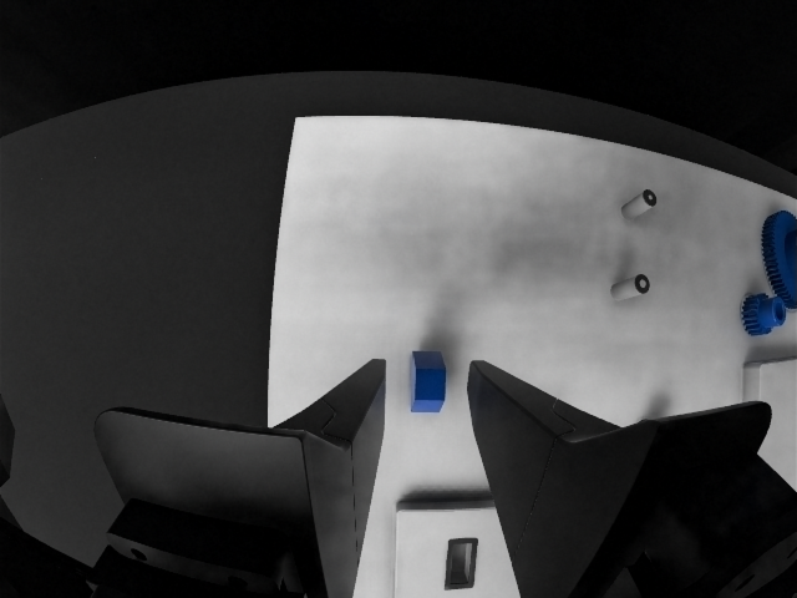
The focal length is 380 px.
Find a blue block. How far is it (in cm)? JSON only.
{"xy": [425, 391], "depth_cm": 11.3}
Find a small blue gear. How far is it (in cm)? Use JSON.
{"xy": [755, 317], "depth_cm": 13.5}
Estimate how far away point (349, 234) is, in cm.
14.7
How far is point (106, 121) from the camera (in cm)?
16.3
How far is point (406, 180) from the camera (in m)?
0.151
